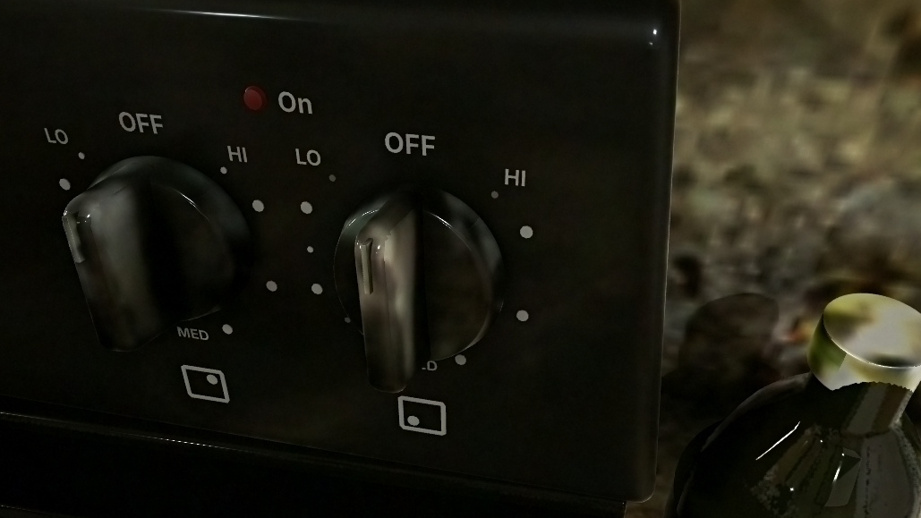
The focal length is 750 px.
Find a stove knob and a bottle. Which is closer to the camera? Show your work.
Stove knob: at (126, 230), depth ≈ 18.9 cm
Bottle: at (771, 500), depth ≈ 23.7 cm
Comparison: 18.9 < 23.7
Closer: stove knob
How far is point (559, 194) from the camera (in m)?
0.182
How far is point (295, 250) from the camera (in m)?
0.208
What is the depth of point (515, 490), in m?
0.297
